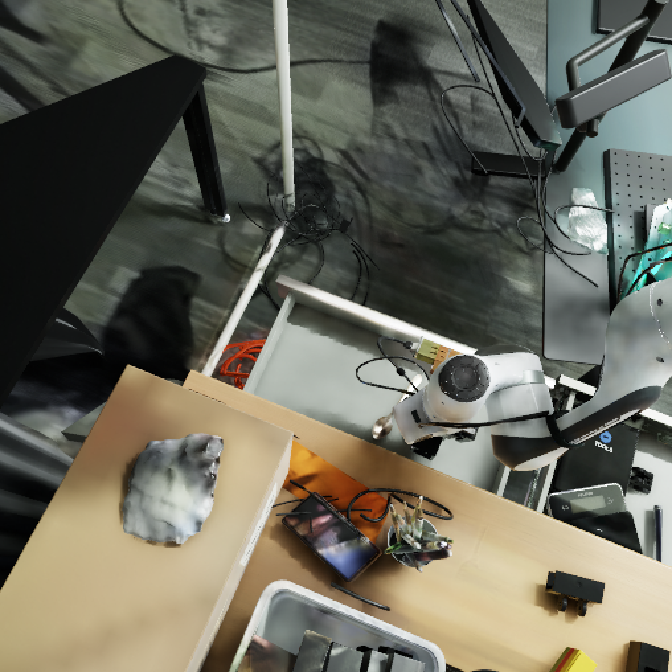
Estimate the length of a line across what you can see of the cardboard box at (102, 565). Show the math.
Actual size ≈ 27.0 cm
Edge pixels: (31, 533), (223, 620)
Size in the image = √((223 − 31)² + (620 − 533)²) = 211 px
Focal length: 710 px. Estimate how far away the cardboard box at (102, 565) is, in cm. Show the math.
Depth = focal length × actual size ÷ size in the image = 710 × 27.0 ÷ 211 = 90.9 cm
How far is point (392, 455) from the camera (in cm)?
119.4
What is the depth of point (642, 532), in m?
1.32
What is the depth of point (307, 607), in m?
1.05
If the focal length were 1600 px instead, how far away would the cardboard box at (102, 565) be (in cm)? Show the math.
Depth = focal length × actual size ÷ size in the image = 1600 × 27.0 ÷ 211 = 204.7 cm
